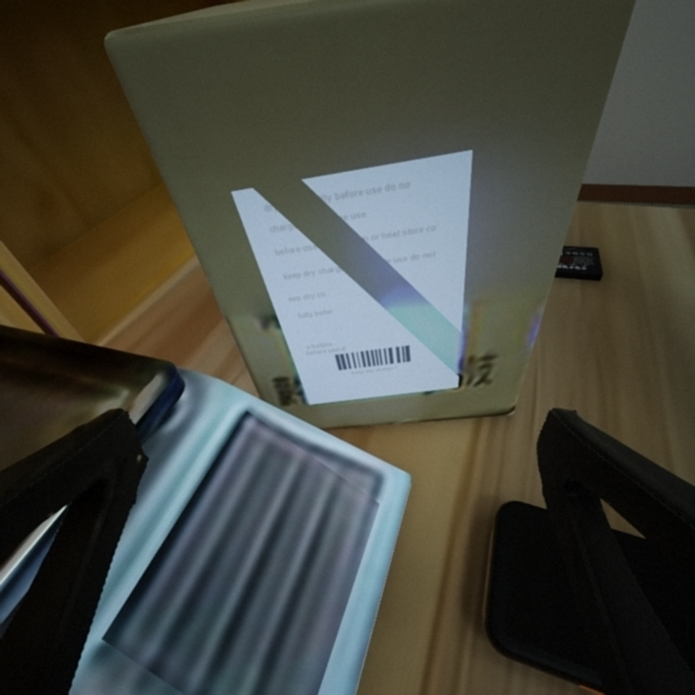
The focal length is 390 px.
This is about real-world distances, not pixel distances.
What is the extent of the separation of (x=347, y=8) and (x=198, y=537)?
213mm

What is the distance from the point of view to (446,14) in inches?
5.30

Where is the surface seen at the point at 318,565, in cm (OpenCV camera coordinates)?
(-1.3, 10.0, 18.0)

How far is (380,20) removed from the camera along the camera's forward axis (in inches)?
5.31

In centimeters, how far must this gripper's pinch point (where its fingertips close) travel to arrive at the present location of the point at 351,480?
13.1

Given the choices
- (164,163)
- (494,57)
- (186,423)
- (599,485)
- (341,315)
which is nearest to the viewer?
(599,485)

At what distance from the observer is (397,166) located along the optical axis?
168 mm

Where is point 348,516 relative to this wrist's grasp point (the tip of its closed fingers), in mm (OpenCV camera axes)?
(3, 66, 108)

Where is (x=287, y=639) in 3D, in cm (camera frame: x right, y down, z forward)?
(-2.5, 12.0, 16.1)

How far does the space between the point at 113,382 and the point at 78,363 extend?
1.20 inches

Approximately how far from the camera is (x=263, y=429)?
209 millimetres

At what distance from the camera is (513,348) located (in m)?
0.245

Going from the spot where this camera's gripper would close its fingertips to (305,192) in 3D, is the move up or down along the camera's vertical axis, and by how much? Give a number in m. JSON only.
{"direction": "up", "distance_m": 0.087}

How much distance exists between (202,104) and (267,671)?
8.71 inches

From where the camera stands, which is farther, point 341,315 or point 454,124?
point 341,315

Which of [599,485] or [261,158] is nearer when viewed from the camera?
[599,485]

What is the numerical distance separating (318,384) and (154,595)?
14.2cm

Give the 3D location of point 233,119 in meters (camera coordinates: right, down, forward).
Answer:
(-0.045, -0.089, 0.154)

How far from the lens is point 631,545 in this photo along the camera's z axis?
200 mm

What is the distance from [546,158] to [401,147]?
0.207 ft

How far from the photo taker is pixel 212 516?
0.178 metres

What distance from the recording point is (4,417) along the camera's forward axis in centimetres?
19.8

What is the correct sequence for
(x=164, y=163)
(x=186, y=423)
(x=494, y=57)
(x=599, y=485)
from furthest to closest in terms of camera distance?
(x=186, y=423) → (x=164, y=163) → (x=494, y=57) → (x=599, y=485)

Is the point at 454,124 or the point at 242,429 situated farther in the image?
the point at 242,429

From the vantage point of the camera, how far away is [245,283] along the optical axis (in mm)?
207

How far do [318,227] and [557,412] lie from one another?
0.138 meters

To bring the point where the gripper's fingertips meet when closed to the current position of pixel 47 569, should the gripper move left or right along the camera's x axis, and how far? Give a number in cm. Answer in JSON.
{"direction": "left", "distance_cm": 5.3}
